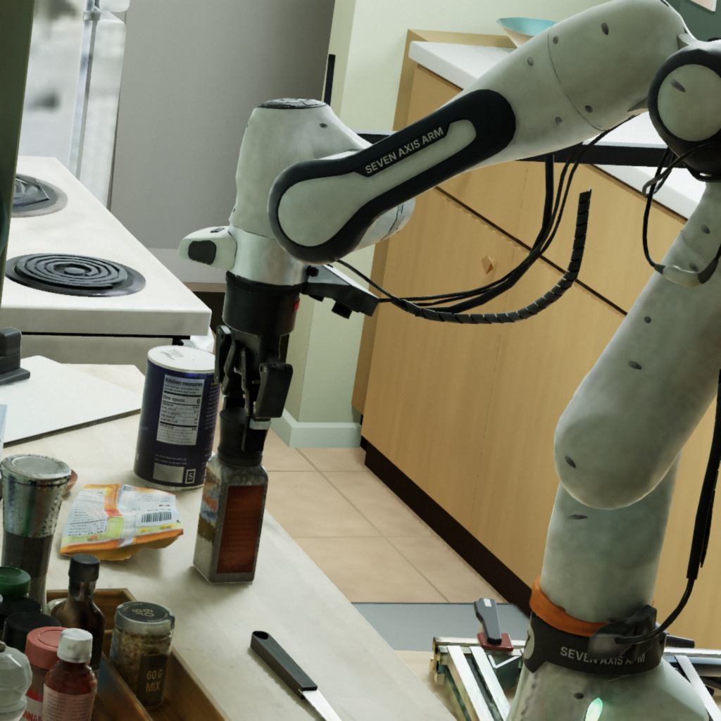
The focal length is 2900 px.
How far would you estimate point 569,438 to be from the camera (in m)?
2.630

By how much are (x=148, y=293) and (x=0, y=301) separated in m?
1.697

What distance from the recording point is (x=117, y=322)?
3817 mm

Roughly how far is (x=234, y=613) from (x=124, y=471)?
395 mm

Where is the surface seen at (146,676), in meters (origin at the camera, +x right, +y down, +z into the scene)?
(-0.193, 0.284, 2.606)

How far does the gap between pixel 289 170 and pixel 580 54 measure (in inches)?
11.71

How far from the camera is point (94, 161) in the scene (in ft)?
15.183

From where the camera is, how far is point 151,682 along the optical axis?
102.78 inches

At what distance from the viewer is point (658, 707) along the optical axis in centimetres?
277.6

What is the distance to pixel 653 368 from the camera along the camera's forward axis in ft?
8.669

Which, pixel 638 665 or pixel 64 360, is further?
pixel 64 360

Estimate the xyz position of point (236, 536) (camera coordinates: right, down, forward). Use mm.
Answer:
(-126, 179, 2947)

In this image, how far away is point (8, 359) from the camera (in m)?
3.449

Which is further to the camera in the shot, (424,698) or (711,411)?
(711,411)

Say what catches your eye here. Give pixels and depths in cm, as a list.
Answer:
- dark blue salt canister [169, 406]: 317.2 cm
- small bottle [70, 694]: 238.9 cm
- glass spice jar [222, 563]: 295.1 cm

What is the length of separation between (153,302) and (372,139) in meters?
0.709

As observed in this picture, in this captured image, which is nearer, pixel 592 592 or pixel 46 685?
pixel 46 685

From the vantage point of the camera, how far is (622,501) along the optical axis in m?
2.635
